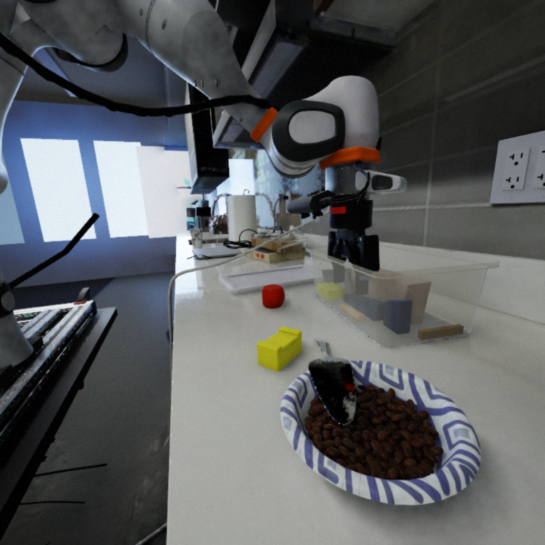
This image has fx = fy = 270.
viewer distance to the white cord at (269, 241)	0.968 m.
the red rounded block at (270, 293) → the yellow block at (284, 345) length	0.220 m.
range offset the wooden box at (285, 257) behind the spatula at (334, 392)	0.904 m.
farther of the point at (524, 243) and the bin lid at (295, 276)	The bin lid at (295, 276).
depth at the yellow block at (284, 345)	0.359 m.
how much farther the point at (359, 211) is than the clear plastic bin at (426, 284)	0.067 m.
